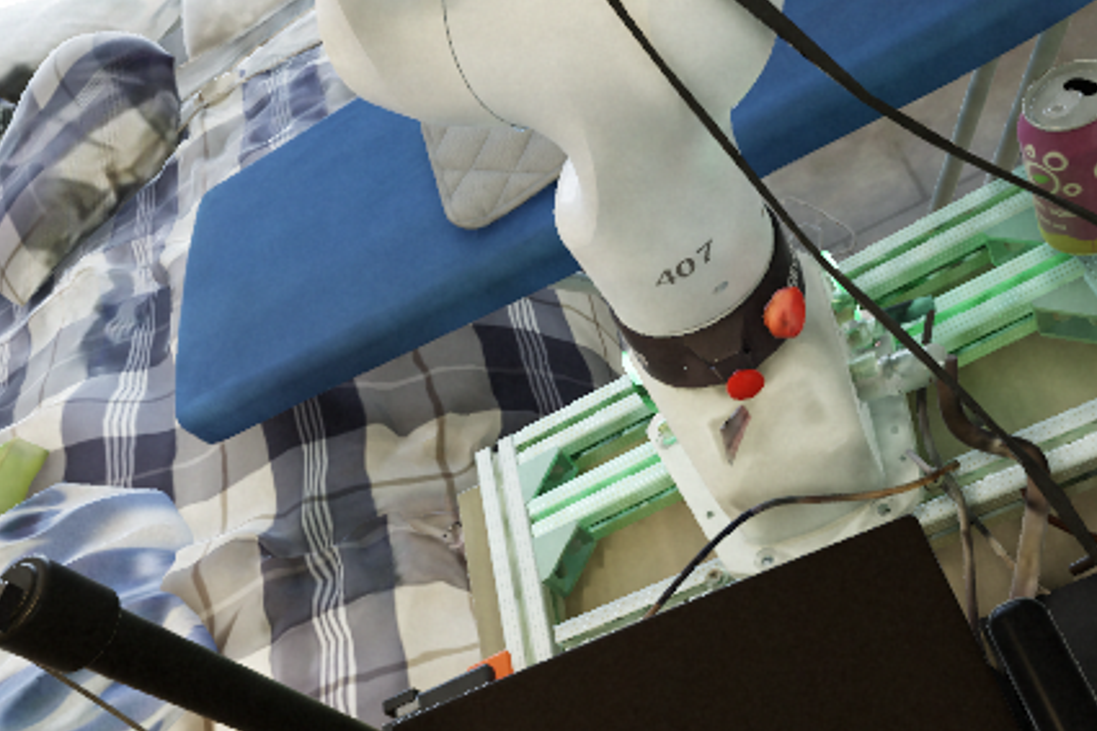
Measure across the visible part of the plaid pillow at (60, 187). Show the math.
Physical size ≈ 49.3 cm
Edges: (0, 291), (148, 39)
Size in the image = √((148 - 0)² + (291 - 39)²) = 292 px
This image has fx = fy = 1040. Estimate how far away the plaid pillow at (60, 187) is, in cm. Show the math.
Depth = focal length · physical size / size in the image = 1040 · 49.3 / 292 = 175.6 cm
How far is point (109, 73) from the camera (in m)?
1.727
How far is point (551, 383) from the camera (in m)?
1.268
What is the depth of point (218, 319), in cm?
107.6
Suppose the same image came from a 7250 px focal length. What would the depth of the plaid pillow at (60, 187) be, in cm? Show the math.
Depth = focal length · physical size / size in the image = 7250 · 49.3 / 292 = 1224.1 cm
